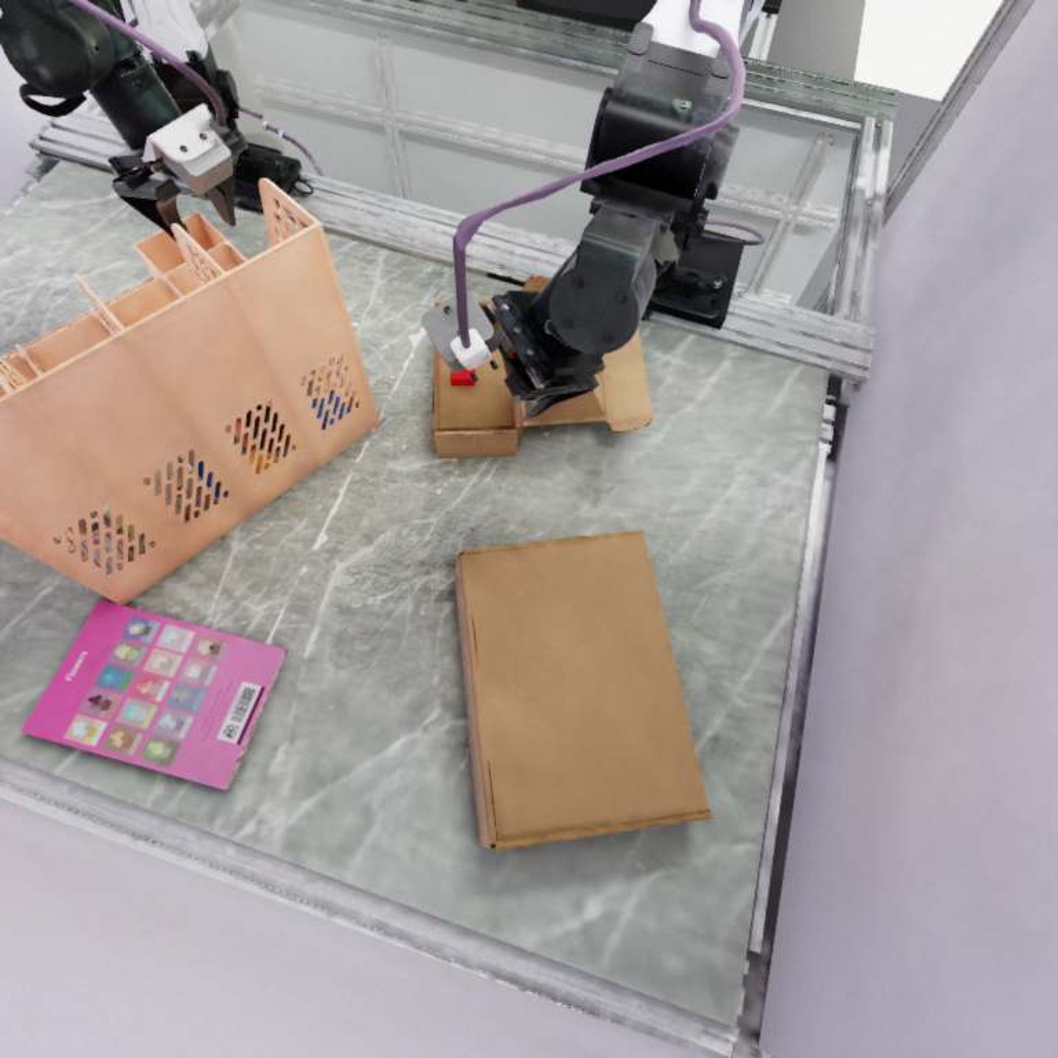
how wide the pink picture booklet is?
13.5 centimetres
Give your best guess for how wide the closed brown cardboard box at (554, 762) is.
19.3 centimetres
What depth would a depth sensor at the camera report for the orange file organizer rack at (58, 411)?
44.1 centimetres
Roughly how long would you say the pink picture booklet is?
20.1 centimetres
